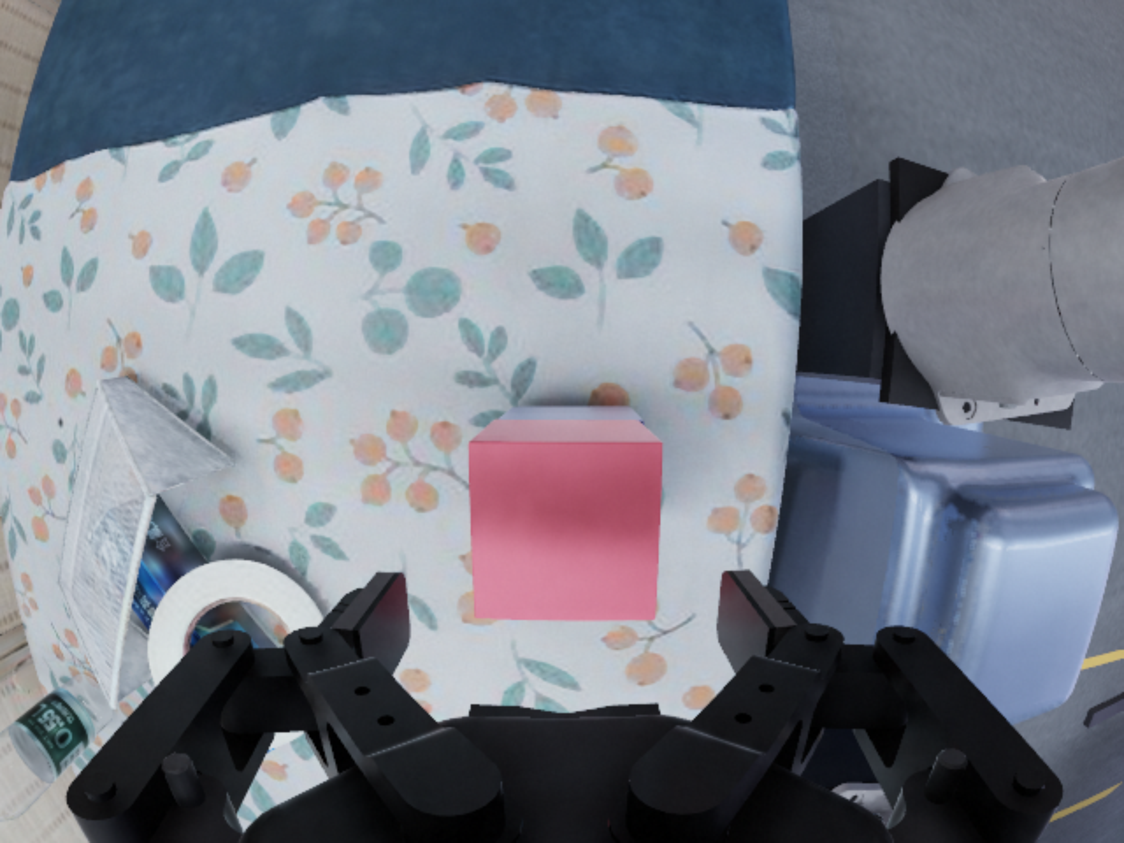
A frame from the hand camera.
1. I need the width of the pinkish-red cube seen at (x=575, y=540). (Unit: cm)
Roughly 6.9 cm.
